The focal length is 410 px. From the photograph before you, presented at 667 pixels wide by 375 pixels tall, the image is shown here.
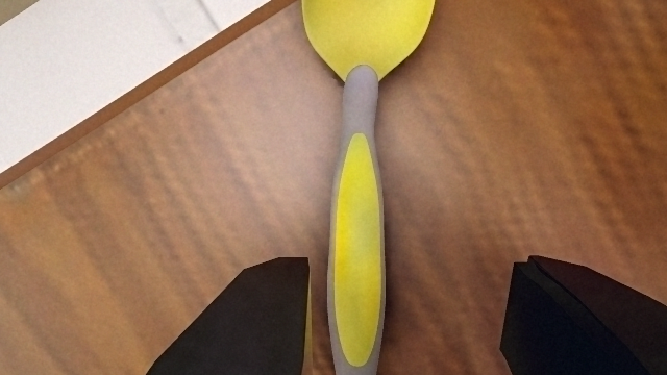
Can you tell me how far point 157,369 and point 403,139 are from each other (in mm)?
99

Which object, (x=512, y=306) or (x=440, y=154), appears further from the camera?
(x=440, y=154)

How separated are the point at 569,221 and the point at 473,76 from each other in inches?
2.16

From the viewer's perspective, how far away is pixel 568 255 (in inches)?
5.08

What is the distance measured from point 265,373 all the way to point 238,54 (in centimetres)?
10.4

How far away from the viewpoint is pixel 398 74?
12.5cm

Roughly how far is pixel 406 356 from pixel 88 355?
4.09 inches

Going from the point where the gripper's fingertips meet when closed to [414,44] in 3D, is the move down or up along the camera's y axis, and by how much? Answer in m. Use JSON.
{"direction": "up", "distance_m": 0.057}

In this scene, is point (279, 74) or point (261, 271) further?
point (279, 74)

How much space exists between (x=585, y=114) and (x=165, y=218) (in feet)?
0.444

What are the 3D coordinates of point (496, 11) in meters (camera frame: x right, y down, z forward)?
(0.050, -0.053, 0.123)

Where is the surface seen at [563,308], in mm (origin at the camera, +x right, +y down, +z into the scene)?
(31, 17, 56)

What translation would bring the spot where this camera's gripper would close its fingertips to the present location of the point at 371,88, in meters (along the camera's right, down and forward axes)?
(-0.004, -0.047, 0.032)

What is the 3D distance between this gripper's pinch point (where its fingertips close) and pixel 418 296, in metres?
0.056

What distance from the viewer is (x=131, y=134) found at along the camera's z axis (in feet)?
0.415

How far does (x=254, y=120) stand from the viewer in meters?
0.126

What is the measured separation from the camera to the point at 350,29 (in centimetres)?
10.5

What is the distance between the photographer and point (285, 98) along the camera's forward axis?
126 millimetres

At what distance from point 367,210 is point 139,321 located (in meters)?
0.083

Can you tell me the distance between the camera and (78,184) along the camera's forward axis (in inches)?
5.03

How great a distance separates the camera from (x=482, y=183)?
0.418 feet

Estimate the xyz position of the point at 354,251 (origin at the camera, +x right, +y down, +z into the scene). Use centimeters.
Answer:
(0.6, 1.8, 11.5)

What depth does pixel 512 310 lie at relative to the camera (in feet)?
0.240

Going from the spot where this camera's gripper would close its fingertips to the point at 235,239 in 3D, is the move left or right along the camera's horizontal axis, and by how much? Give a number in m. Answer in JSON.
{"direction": "left", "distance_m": 0.045}
